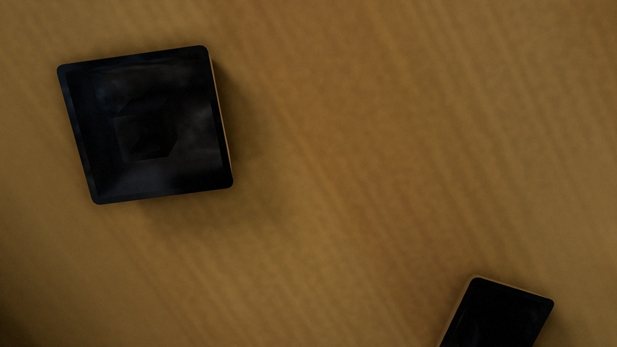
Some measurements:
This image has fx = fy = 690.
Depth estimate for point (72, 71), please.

8.1 cm

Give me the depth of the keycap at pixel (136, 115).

8.0 cm

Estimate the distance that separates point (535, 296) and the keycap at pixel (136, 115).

5.6 cm

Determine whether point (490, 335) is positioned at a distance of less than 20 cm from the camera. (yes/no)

yes

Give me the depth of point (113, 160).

9.0 cm

